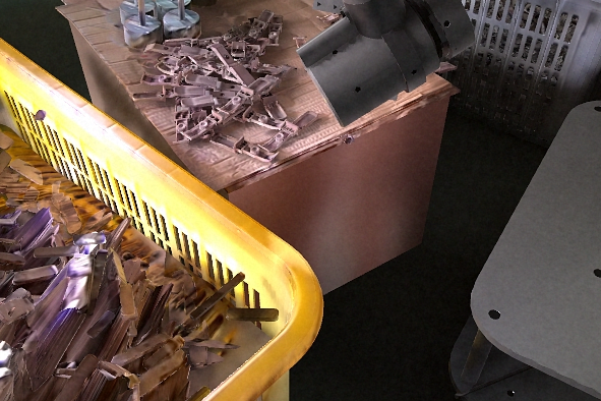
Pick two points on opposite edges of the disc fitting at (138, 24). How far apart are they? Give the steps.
Real span: about 5.8 cm
Opposite edges: (124, 24), (161, 24)
Span in pixels = 161 - 124 = 37 px
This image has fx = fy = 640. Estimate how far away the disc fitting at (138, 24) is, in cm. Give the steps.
Distance from the camera = focal length * real span / span in pixels = 640 * 5.8 / 37 = 100.3 cm
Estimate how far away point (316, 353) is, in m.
1.019
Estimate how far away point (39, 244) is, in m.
0.930
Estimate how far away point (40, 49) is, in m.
1.658
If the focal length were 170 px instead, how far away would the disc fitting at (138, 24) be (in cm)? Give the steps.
Distance from the camera = focal length * real span / span in pixels = 170 * 5.8 / 37 = 26.6 cm
